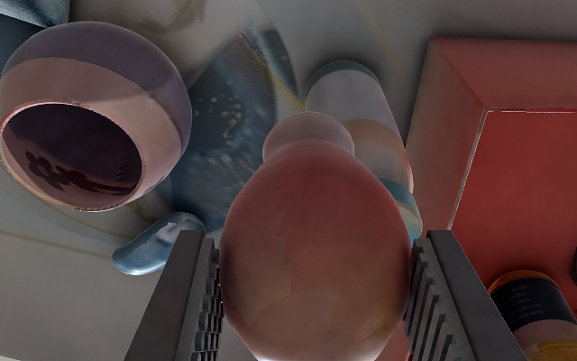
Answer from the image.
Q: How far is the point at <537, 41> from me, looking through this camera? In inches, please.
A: 12.3 inches
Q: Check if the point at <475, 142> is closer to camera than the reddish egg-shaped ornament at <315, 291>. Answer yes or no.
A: No
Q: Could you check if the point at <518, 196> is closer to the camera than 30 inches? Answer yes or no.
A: Yes
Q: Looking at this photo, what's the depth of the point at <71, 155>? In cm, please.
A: 32.6 centimeters
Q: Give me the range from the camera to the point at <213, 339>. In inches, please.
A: 3.5 inches
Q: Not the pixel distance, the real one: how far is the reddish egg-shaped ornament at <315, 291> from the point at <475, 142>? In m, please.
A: 0.175 meters
